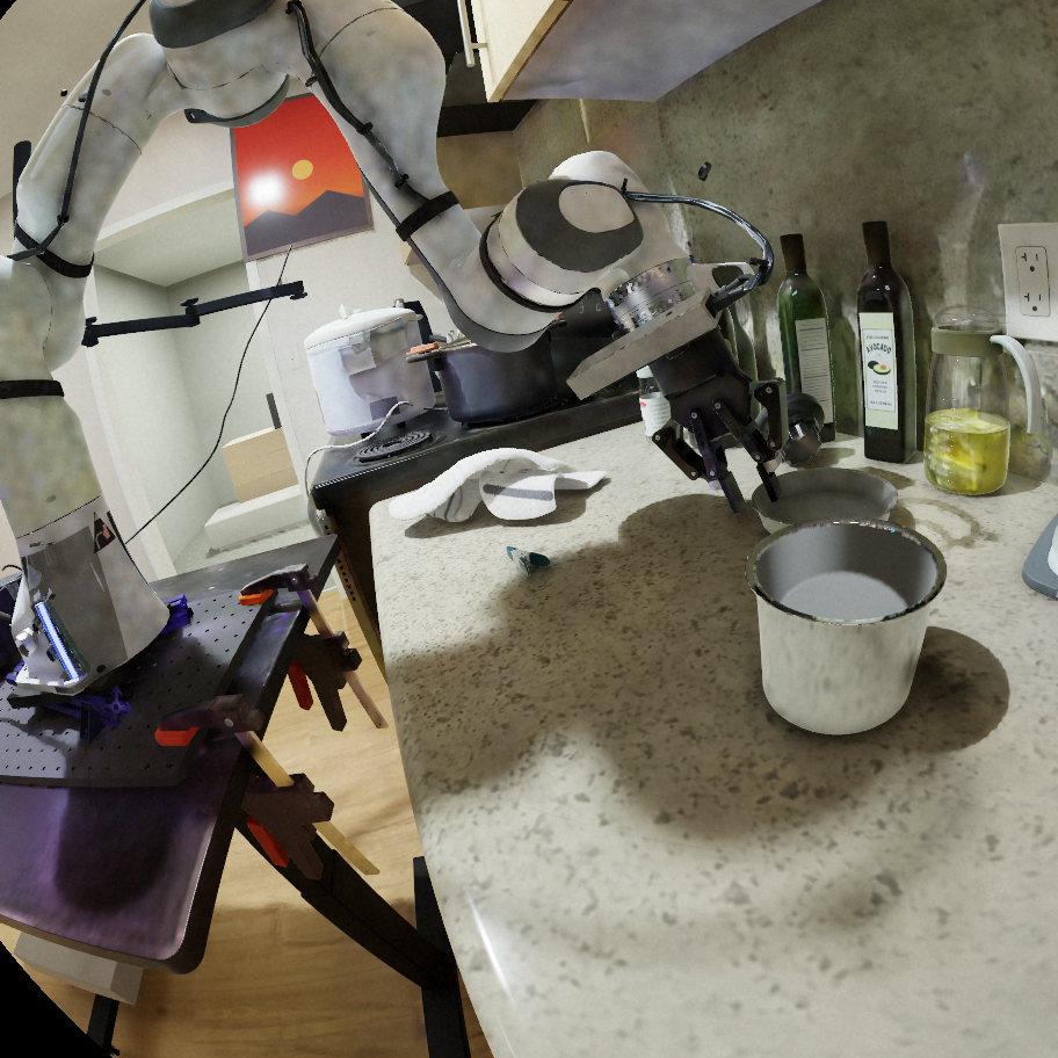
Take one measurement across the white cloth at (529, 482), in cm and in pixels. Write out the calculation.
Physical size ≈ 21.4 cm
Endpoints: (422, 487), (599, 480)
Size in the image = √((599 − 422)² + (487 − 480)²) = 177 px
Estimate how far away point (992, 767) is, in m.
0.167
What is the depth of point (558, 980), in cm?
12.9
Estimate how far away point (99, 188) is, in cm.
25.0
